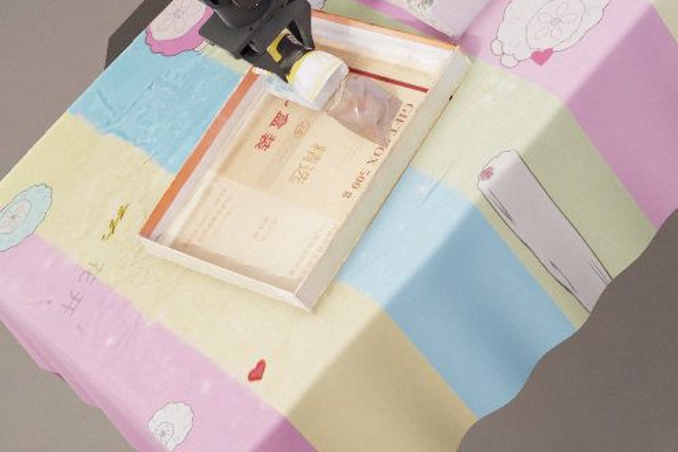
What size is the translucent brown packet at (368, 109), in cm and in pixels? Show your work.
Physical size ≈ 6.3 cm
Opposite edges: (337, 91), (392, 123)
Size in pixels = sqrt((392 - 337)^2 + (123 - 91)^2) = 64 px
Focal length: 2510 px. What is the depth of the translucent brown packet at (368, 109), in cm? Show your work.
Depth = focal length * physical size / size in pixels = 2510 * 6.3 / 64 = 247.1 cm
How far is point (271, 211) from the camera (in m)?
2.51
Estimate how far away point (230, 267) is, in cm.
249.0
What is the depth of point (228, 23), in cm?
247.4
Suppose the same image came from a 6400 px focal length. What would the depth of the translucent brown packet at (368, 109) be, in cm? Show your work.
Depth = focal length * physical size / size in pixels = 6400 * 6.3 / 64 = 630.0 cm
